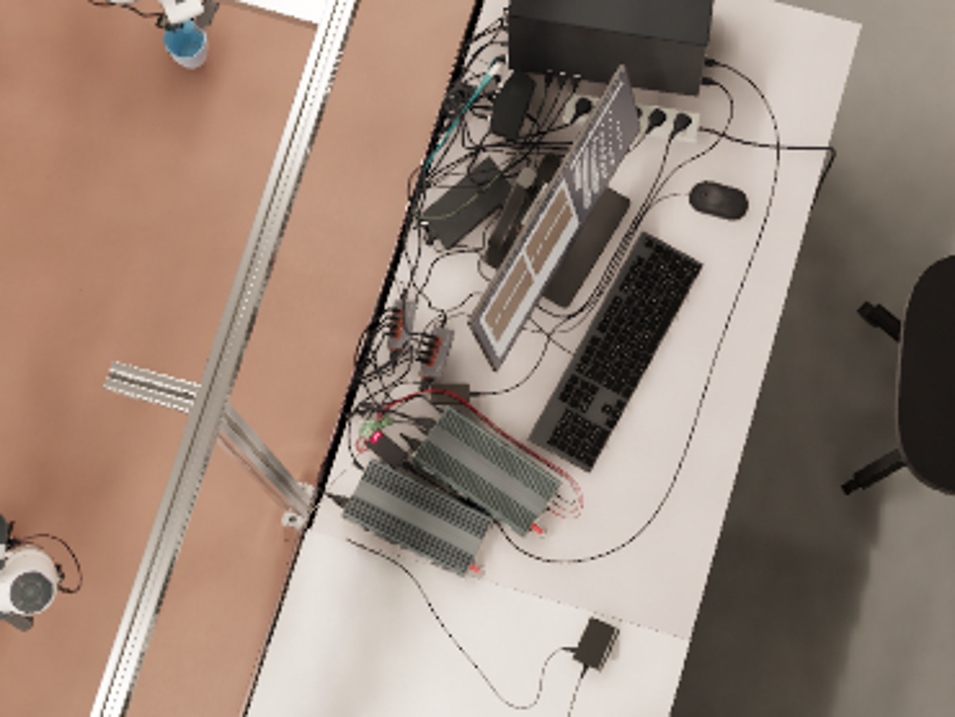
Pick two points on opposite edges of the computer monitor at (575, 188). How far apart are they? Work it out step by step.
Physical size ≈ 53.0 cm
Edge pixels: (480, 346), (632, 95)
Apparent size = √((632 - 480)² + (346 - 95)²) = 293 px
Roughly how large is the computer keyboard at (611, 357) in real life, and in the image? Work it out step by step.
Physical size ≈ 44.0 cm
Edge pixels: (558, 456), (673, 247)
Apparent size = √((673 - 558)² + (456 - 247)²) = 239 px
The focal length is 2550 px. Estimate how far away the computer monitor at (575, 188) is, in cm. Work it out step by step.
Distance = focal length · physical size / apparent size = 2550 · 53.0 / 293 = 461.3 cm
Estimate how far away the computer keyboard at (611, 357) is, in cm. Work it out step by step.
Distance = focal length · physical size / apparent size = 2550 · 44.0 / 239 = 469.5 cm
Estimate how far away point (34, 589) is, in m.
4.043
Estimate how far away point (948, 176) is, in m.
5.475
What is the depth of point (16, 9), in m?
4.857
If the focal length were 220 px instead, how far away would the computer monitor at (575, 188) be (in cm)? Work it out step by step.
Distance = focal length · physical size / apparent size = 220 · 53.0 / 293 = 39.8 cm
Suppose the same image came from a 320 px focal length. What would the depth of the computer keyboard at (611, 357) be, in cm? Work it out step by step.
Distance = focal length · physical size / apparent size = 320 · 44.0 / 239 = 58.9 cm
